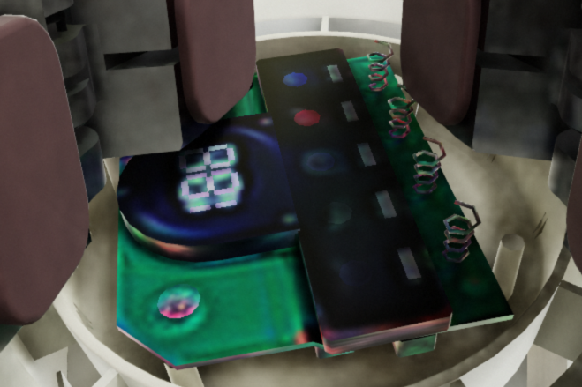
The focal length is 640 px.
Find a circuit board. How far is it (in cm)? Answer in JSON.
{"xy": [228, 267], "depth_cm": 11.9}
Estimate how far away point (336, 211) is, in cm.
12.2
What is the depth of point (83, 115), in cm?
9.6
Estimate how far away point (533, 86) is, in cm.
10.6
